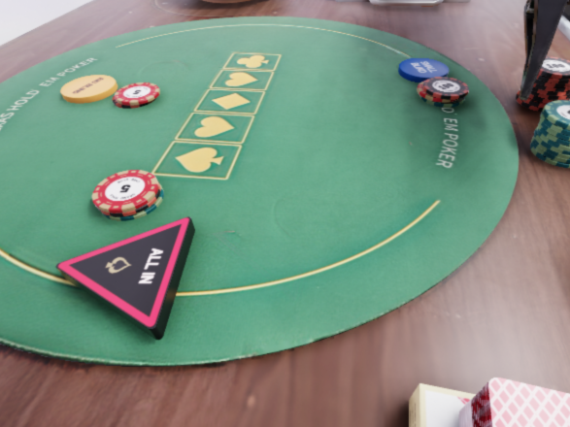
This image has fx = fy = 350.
> The spot at x=66, y=61 or the round blind button at x=74, y=93: which one is nearer the camera? Reply in plain English.
In this photo, of the spot at x=66, y=61 and the round blind button at x=74, y=93, the one closer to the camera is the round blind button at x=74, y=93.
> The green poker mat at x=13, y=180 or the spot at x=535, y=321: which one is nearer the camera? Reply in plain English.
In this photo, of the green poker mat at x=13, y=180 and the spot at x=535, y=321, the one closer to the camera is the spot at x=535, y=321.
> The spot at x=494, y=186 or the spot at x=38, y=90: which one is nearer the camera? Reply in plain English.
In this photo, of the spot at x=494, y=186 and the spot at x=38, y=90, the one closer to the camera is the spot at x=494, y=186.
> The spot at x=229, y=405 or the spot at x=235, y=23: which one is nearer the camera? Reply in plain English.
In this photo, of the spot at x=229, y=405 and the spot at x=235, y=23, the one closer to the camera is the spot at x=229, y=405.
> Please tell me the depth of the spot at x=31, y=142 as seen from the camera. Answer in centimeters. Reply in plain English.
In this image, the depth of the spot at x=31, y=142 is roughly 29.3 cm.
> Find the distance between the green poker mat at x=13, y=180 and the round blind button at x=74, y=93. Answer in centimeters. Reply in plain English.
As the crow flies, the green poker mat at x=13, y=180 to the round blind button at x=74, y=93 is 11.9 cm.
